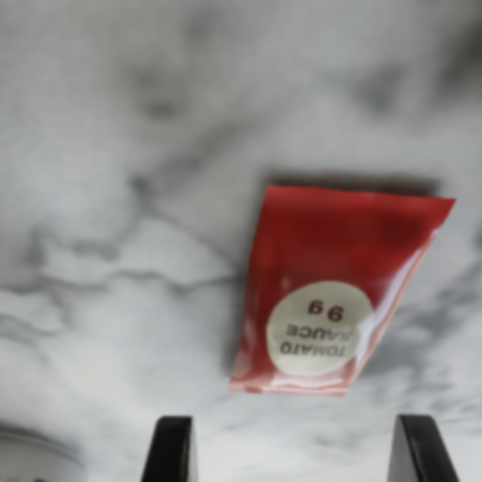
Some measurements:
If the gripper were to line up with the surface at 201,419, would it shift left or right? left
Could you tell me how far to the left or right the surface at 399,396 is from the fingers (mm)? right by 27
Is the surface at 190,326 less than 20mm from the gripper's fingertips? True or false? False
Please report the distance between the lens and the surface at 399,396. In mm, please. 131
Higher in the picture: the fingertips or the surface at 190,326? The surface at 190,326
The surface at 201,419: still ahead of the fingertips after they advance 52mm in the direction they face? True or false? False
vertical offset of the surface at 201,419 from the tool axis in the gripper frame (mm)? down by 19
